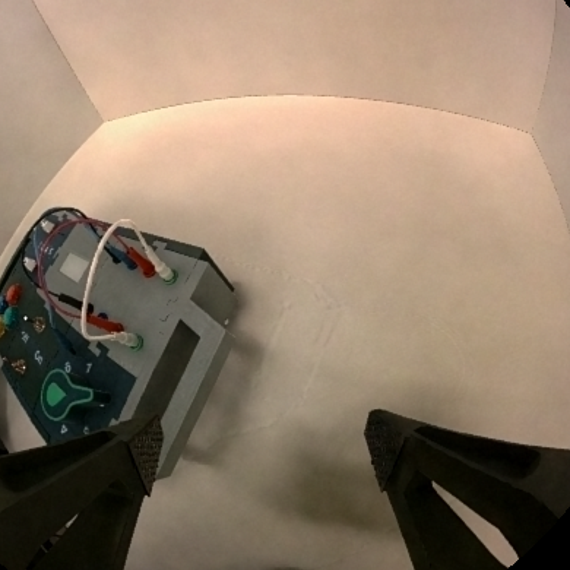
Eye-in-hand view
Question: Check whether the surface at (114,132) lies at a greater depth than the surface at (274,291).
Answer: yes

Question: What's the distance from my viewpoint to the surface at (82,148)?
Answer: 55.0 centimeters

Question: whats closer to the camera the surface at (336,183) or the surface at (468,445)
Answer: the surface at (468,445)

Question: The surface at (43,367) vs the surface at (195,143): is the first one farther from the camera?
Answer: no

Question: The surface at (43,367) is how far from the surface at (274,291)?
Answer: 24.3 centimeters

